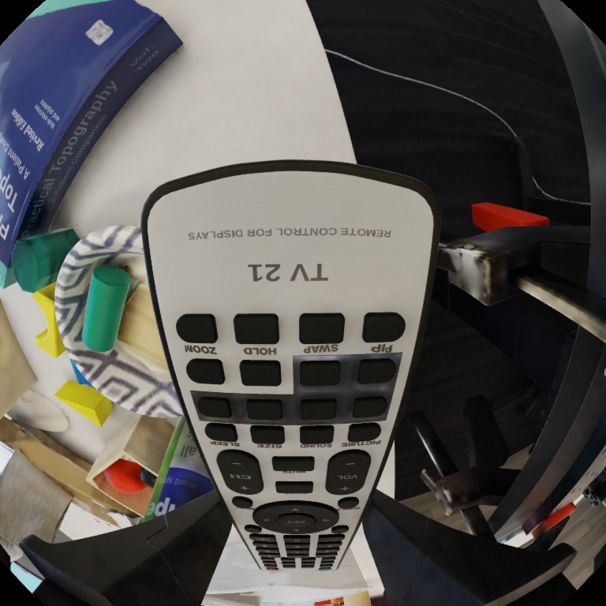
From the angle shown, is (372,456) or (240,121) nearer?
(372,456)

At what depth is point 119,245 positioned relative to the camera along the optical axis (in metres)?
0.139

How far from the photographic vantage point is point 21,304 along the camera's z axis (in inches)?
7.13

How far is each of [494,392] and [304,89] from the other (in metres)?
1.728

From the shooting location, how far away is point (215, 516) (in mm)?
64

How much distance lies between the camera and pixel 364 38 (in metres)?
0.647

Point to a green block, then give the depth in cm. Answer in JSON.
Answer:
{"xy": [95, 328], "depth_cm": 15.6}

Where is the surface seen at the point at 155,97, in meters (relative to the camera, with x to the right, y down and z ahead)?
(-0.105, -0.146, 0.136)

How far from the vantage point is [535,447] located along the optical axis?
0.307 feet

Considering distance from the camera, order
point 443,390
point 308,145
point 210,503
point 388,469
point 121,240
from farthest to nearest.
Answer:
1. point 443,390
2. point 388,469
3. point 308,145
4. point 121,240
5. point 210,503

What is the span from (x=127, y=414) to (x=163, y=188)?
0.955 ft

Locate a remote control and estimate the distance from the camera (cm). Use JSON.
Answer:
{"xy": [309, 441], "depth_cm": 5.4}

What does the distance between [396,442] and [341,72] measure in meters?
1.739

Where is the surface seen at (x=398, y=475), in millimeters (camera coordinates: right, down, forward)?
(630, 1133, 1478)

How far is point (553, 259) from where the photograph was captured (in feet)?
0.274

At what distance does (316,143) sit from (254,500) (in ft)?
0.626

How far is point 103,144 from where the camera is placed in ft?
0.470

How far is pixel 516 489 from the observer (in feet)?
0.346
